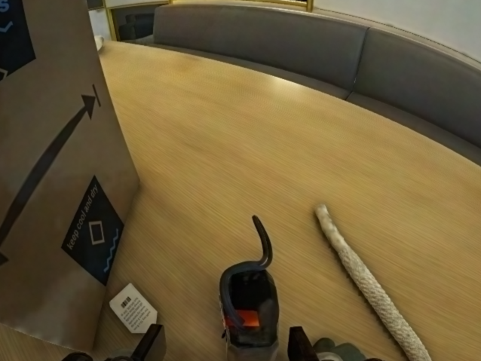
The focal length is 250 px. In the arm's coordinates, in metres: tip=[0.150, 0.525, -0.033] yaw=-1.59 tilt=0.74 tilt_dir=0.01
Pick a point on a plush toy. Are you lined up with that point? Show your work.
Plush toy: pixel (142, 310)
Spot straight below the gripper: (227, 334)
Error right in the picture ≈ -0.074 m
Error up in the picture ≈ 0.022 m
Picture right, in the arm's axes = (cos(yaw), sin(yaw)) = (cos(-1.59), sin(-1.59)) = (-0.019, -1.000)
Picture up, in the arm's axes = (-sin(yaw), cos(yaw)) = (1.000, -0.019)
Move = error right * picture right + error up * picture up = -0.074 * (-0.019, -1.000) + 0.022 * (1.000, -0.019) = (0.023, 0.074) m
Goal = tip + move = (0.150, 0.525) + (0.023, 0.074) = (0.173, 0.599) m
Length of the move = sqrt(0.023^2 + 0.074^2) = 0.077 m
Lined up (within 0.02 m)? 0.077 >= 0.02, so no
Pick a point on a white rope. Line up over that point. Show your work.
White rope: pixel (364, 282)
Spot straight below the gripper: (227, 334)
Error right in the picture ≈ 0.117 m
Error up in the picture ≈ 0.038 m
Picture right, in the arm's axes = (cos(yaw), sin(yaw)) = (cos(-1.59), sin(-1.59)) = (-0.019, -1.000)
Picture up, in the arm's axes = (-sin(yaw), cos(yaw)) = (1.000, -0.019)
Move = error right * picture right + error up * picture up = 0.117 * (-0.019, -1.000) + 0.038 * (1.000, -0.019) = (0.036, -0.118) m
Goal = tip + move = (0.150, 0.525) + (0.036, -0.118) = (0.186, 0.407) m
Length of the move = sqrt(0.036^2 + (-0.118)^2) = 0.123 m
Lined up already (within 0.02 m)? 0.123 >= 0.02, so no
